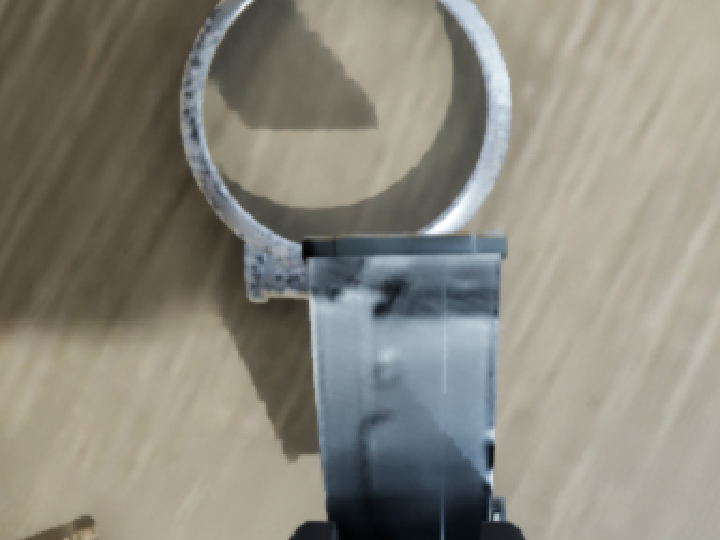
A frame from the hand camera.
Question: What's the z-distance of the silver watch case at (288, 138) from the camera? (in millimeters) Format: JSON
Answer: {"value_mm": 181}

Question: Could you estimate how far point (481, 63) is from the camera? (in millimeters) Format: JSON
Answer: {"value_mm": 178}

Question: How far does point (534, 397) lie from the point of view of this shot? (in millimeters) Format: JSON
Answer: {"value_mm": 187}

